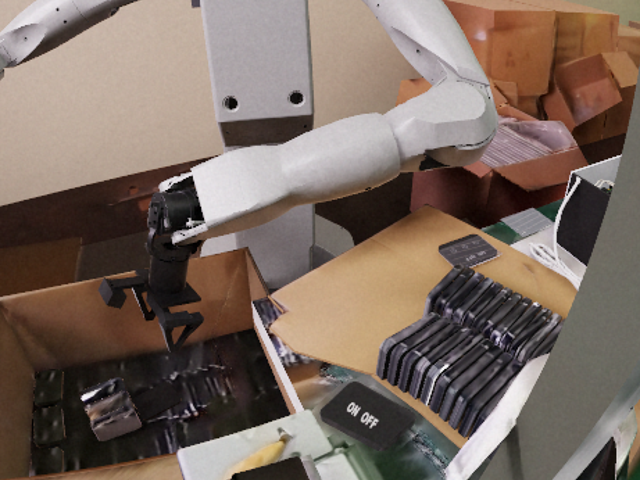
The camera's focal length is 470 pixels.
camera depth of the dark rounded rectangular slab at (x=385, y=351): 19.6 in
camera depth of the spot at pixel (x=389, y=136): 24.1 in
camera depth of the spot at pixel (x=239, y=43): 29.6 in
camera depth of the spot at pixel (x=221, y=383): 34.4 in
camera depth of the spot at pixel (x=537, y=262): 27.6 in
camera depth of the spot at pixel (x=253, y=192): 23.5 in
